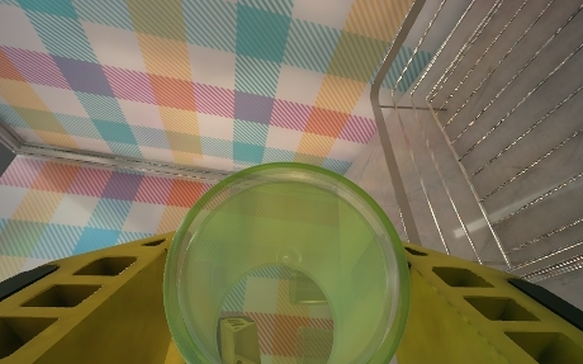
Question: Distance from point x=195, y=146 to the large green cup at pixel x=341, y=301?
Answer: Around 73.1 centimeters.

Question: For this image, determine the depth of the large green cup at pixel x=341, y=301.
Answer: Around 6.1 centimeters.

Question: Camera distance of point x=52, y=105?
Answer: Around 61.2 centimeters.

Question: Which lies at a shorter distance from the camera: point x=393, y=138 or point x=515, y=183?
Answer: Point x=515, y=183.

Question: How much distance lies between point x=515, y=183 and point x=52, y=105, point to point?
Answer: Around 89.1 centimeters.

Question: Guess how far point x=252, y=88 is from the lens.
Answer: Around 54.1 centimeters.

Question: Point x=536, y=140 is how far from the camera?
Answer: Around 25.9 centimeters.

Question: Point x=48, y=29 vs point x=195, y=146: is the first one farther from the camera? (yes/no)
Answer: No.

